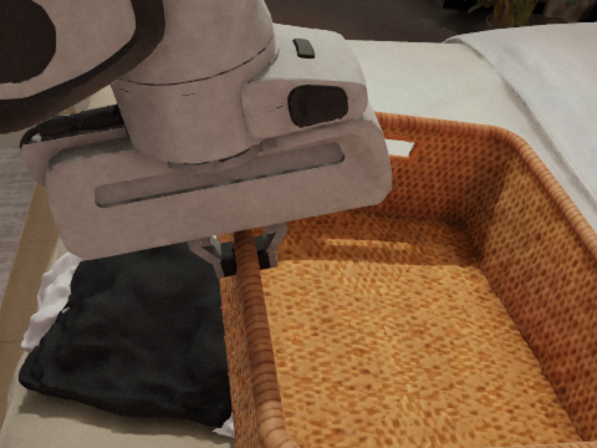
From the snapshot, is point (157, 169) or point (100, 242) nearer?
point (157, 169)

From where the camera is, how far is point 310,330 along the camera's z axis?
0.52 metres

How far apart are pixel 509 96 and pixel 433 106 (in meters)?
0.18

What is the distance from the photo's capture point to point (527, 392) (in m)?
0.52

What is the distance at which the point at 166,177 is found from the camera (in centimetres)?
36.5

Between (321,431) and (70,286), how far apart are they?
487mm

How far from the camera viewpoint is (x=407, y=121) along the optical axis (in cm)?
59.5

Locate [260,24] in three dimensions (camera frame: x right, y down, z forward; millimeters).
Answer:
(-18, -96, 309)

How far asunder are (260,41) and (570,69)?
1.19 m

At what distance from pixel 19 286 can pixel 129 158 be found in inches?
34.74

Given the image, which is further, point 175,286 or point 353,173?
point 175,286

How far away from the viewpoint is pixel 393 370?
50.7 cm

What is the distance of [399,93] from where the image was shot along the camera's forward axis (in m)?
1.24

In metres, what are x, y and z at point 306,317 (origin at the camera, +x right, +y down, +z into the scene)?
(0.007, 0.078, 0.532)

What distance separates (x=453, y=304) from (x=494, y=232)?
9.3 centimetres

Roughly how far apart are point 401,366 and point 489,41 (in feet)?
3.70

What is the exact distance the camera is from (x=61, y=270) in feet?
2.89

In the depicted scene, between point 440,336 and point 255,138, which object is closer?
point 255,138

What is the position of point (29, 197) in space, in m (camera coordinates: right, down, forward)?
(-0.687, -0.069, 1.677)

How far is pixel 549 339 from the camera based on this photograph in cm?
53.5

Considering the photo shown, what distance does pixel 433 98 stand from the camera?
123.2 cm

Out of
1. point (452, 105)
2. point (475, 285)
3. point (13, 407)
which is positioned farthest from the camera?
point (452, 105)

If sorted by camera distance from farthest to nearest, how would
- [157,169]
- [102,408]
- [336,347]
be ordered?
[102,408] > [336,347] > [157,169]
